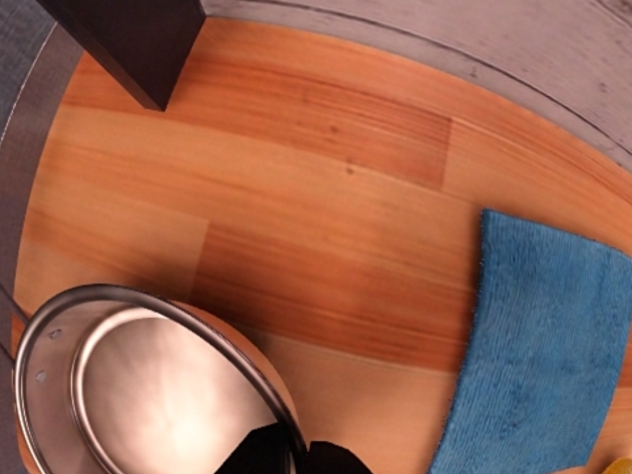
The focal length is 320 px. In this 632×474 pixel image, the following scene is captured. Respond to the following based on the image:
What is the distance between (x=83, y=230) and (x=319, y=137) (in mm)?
95

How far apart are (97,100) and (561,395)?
9.12 inches

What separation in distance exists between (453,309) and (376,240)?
0.038 metres

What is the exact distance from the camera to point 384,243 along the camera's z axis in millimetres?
105

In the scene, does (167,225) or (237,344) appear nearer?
(237,344)

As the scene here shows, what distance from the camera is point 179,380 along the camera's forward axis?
0.298ft

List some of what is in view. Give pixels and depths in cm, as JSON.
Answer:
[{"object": "blue cloth", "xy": [563, 363], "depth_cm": 9.9}]

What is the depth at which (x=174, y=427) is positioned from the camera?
8.9 cm

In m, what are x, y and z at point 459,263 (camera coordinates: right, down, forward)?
(0.050, 0.009, 0.106)

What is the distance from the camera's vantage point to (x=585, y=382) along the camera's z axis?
0.326 ft

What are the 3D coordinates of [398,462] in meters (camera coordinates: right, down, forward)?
(0.033, 0.087, 0.101)

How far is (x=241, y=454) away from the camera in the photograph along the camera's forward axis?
5.7 centimetres

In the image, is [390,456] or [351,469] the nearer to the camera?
[351,469]

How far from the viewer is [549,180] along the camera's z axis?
10.9cm

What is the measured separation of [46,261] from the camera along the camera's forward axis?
0.100 meters

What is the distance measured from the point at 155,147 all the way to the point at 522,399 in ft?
0.555

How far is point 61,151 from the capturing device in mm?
102

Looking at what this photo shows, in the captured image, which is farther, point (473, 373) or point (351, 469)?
point (473, 373)
